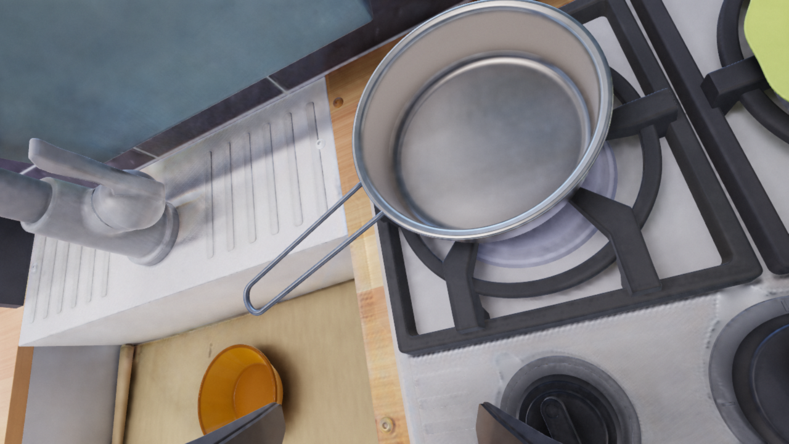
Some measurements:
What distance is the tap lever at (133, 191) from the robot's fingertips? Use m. Estimated at 0.203 metres.
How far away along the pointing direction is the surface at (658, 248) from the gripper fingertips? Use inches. Around 2.2 inches forward.
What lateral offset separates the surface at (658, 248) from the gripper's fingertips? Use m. Estimate: 0.105 metres to the right.
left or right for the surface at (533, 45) From what I can see, right.
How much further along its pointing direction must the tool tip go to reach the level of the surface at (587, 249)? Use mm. Roughly 64 millimetres.
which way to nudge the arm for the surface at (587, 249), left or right Right, I think.
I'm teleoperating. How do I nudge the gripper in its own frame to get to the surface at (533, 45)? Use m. Move the gripper 0.062 metres to the right, 0.088 metres up and 0.108 metres forward.
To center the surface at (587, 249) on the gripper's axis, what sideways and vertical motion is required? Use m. The in-plane displacement from the gripper axis to the surface at (587, 249) amounts to 0.083 metres to the right and 0.015 metres up.
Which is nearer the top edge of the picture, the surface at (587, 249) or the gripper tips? The surface at (587, 249) is closer to the top edge than the gripper tips.
